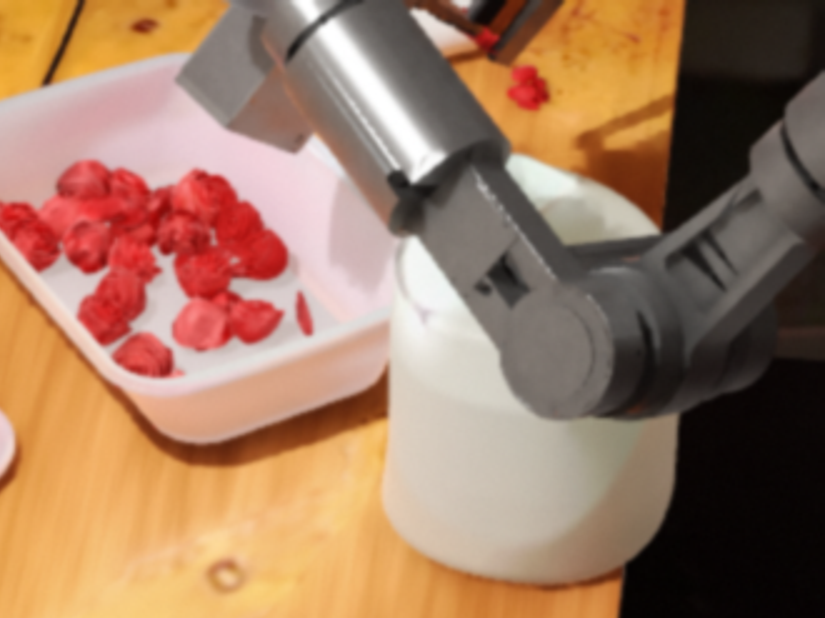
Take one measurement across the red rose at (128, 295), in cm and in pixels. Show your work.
True span ≈ 3.0 cm
Opposite edges: (103, 275), (144, 308)
Apparent span = sqrt((144 - 103)^2 + (308 - 275)^2) = 53 px
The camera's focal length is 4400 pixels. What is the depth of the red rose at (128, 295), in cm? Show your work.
Depth = focal length * true span / apparent span = 4400 * 3.0 / 53 = 249.1 cm
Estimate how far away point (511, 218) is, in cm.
206.1
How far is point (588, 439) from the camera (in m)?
2.26
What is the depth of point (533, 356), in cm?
205.6
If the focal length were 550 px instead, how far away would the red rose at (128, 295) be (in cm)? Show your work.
Depth = focal length * true span / apparent span = 550 * 3.0 / 53 = 31.1 cm
